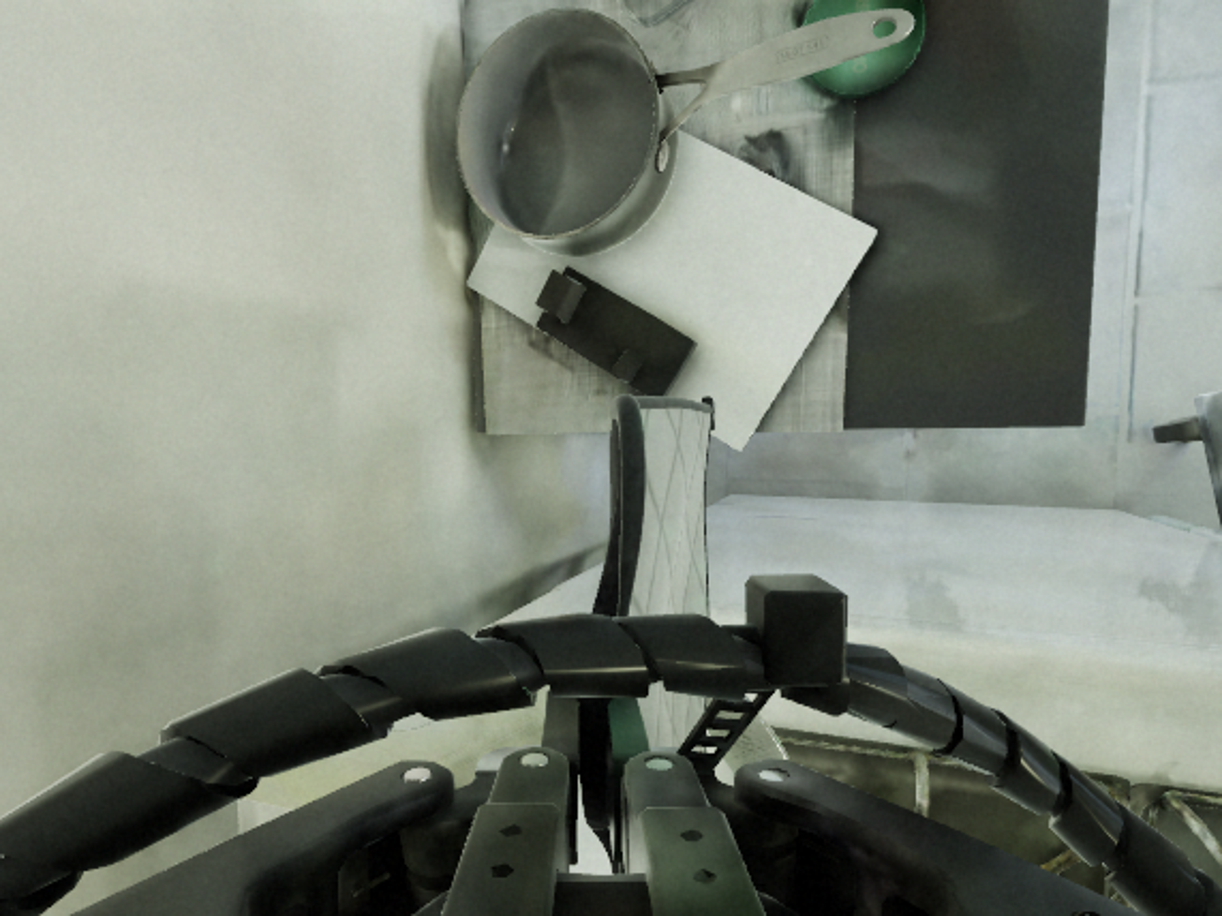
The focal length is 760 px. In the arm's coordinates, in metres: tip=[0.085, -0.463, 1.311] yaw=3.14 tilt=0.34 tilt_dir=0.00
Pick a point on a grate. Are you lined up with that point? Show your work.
Grate: at (919, 756)
Where the gripper would land: (826, 468)
Error right in the picture ~ 0.095 m
Error up in the picture ~ -0.129 m
Picture right, in the arm's axes = (cos(yaw), sin(yaw)) = (cos(3.14), sin(3.14)) = (-1.000, 0.002)
Picture up, in the arm's axes = (-sin(yaw), cos(yaw)) = (-0.002, -1.000)
Move = error right * picture right + error up * picture up = 0.095 * (-1.000, 0.002) + (-0.129) * (-0.002, -1.000) = (-0.095, 0.129) m
Target = tip + move = (0.085, -0.463) + (-0.095, 0.129) = (-0.010, -0.334) m
Distance to move = sqrt((-0.095)**2 + 0.129**2) = 0.160 m
Lined up (within 0.02 m)? 0.160 >= 0.02, so no
